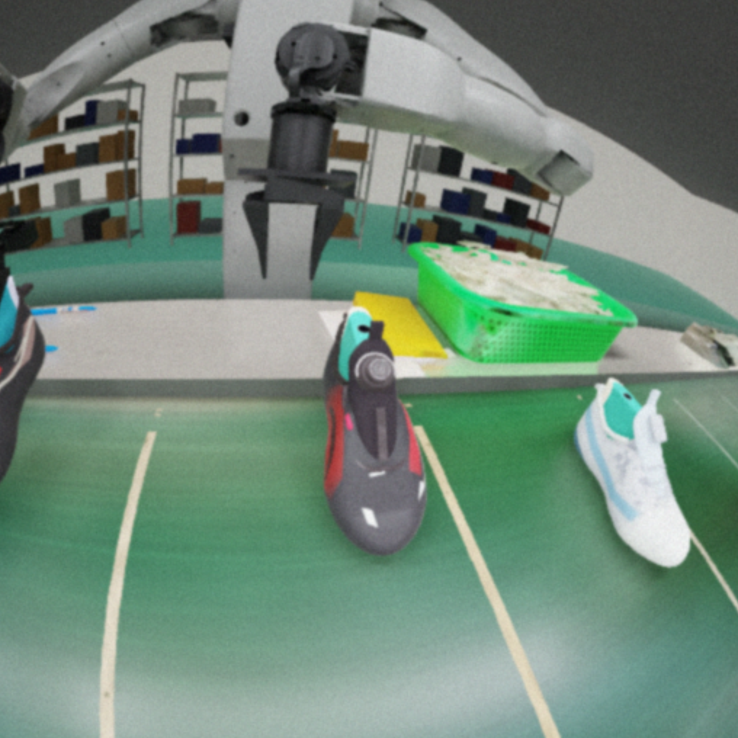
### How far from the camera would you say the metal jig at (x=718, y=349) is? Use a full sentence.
The z-distance from the camera to the metal jig at (x=718, y=349) is 29 inches.

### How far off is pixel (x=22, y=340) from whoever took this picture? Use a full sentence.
In camera coordinates, pixel (x=22, y=340) has a depth of 10 inches.

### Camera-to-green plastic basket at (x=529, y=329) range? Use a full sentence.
From the lens, the green plastic basket at (x=529, y=329) is about 19 inches away.

